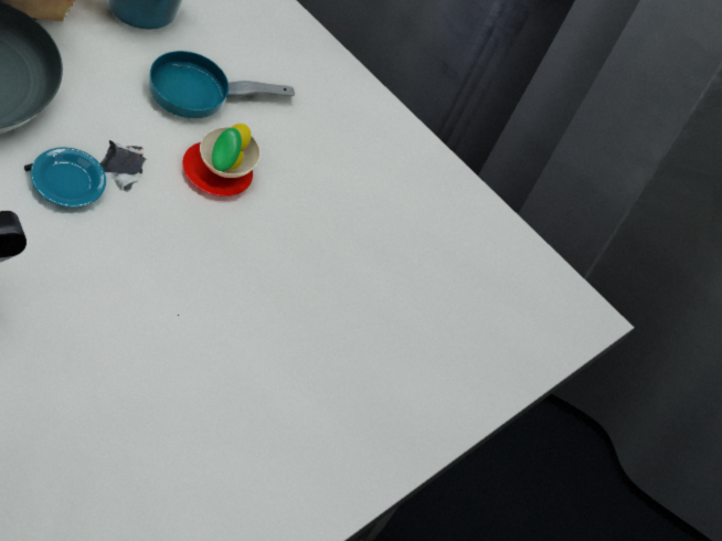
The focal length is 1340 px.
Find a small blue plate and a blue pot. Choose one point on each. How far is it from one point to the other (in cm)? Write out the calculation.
Small blue plate: at (71, 171), depth ~ 173.9 cm
Blue pot: at (137, 12), depth ~ 191.9 cm
Offset in the image plane ~ 24.1 cm
Depth offset = 191.9 - 173.9 = 18.0 cm
Straight-line distance = sqrt(offset in the image plane**2 + depth offset**2) = sqrt(24.1**2 + 18.0**2) = 30.1 cm
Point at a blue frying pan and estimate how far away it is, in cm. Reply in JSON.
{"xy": [178, 92], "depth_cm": 187.9}
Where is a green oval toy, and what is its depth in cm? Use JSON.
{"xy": [229, 145], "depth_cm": 176.6}
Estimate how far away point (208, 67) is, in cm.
191.4
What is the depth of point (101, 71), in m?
1.87
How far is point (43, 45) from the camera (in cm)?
185.1
